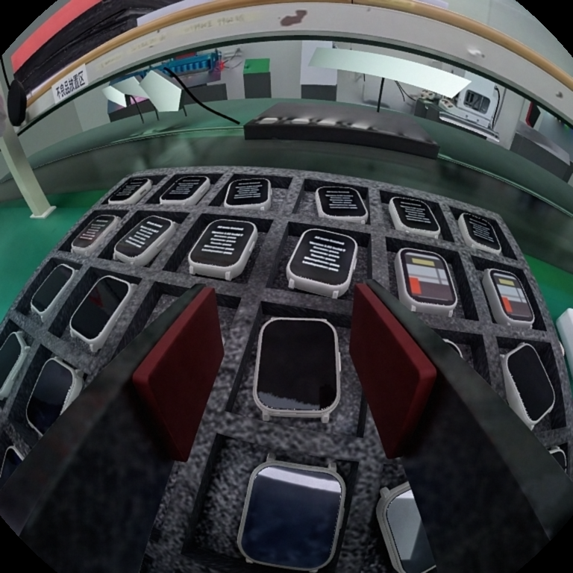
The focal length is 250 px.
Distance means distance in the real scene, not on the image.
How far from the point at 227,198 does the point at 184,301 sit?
0.516 ft

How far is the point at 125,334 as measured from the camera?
11.8 cm

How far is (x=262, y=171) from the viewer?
0.22m

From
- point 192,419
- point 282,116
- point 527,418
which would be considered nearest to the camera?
point 192,419

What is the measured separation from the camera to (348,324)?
0.425 ft

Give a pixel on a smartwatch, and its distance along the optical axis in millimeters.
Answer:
(308, 392), 100 millimeters

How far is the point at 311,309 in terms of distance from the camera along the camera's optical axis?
0.13 m

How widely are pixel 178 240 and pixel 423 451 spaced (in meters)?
0.17

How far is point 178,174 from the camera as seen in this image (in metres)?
0.23

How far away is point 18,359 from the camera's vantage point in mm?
99

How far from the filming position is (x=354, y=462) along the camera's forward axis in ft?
0.28

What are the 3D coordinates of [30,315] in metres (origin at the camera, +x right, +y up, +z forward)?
(-0.221, -0.025, 0.136)

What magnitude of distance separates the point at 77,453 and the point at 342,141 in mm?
594

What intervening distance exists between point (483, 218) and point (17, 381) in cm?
40.3

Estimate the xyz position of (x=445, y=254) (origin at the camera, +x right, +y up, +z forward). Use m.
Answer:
(0.116, 0.024, 0.158)

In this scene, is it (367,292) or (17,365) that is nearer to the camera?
(367,292)

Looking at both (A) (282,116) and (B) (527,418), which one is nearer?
(B) (527,418)

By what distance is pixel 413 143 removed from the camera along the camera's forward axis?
1.477ft
